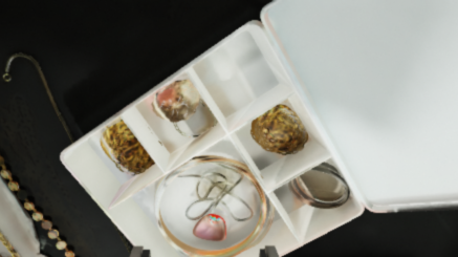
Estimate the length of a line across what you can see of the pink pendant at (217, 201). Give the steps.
Physical size ~ 3.2 cm
Edges: (186, 209), (238, 196)
Apparent size = sqrt((238 - 186)**2 + (209 - 196)**2) = 54 px
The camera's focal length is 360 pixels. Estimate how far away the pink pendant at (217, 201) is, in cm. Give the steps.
Depth = focal length * physical size / apparent size = 360 * 3.2 / 54 = 21.3 cm
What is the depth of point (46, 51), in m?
0.188
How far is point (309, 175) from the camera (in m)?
0.202
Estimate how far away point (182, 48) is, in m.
0.187
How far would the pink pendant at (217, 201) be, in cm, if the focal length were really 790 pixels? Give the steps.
Depth = focal length * physical size / apparent size = 790 * 3.2 / 54 = 46.8 cm
